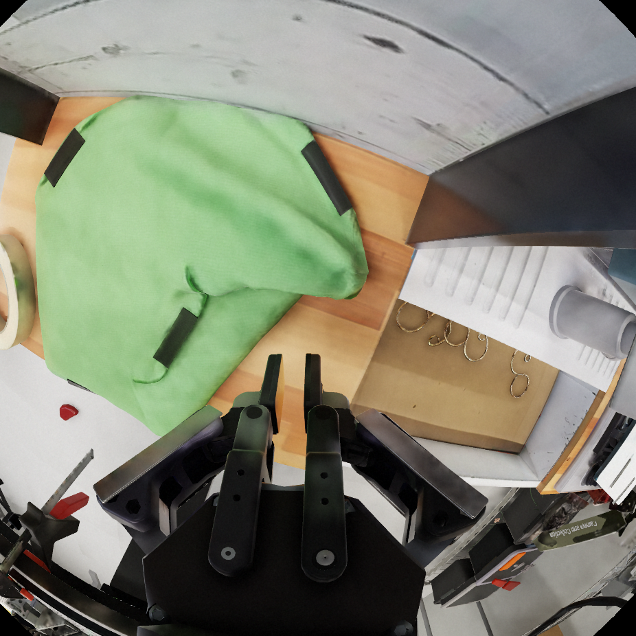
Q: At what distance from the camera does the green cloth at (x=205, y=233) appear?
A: About 15 centimeters.
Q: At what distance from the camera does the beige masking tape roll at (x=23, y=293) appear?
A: About 17 centimeters.
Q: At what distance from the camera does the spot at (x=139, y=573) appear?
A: About 23 centimeters.
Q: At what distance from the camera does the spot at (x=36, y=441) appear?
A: About 92 centimeters.
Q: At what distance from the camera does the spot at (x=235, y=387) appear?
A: About 21 centimeters.
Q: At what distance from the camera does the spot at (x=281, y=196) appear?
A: About 16 centimeters.
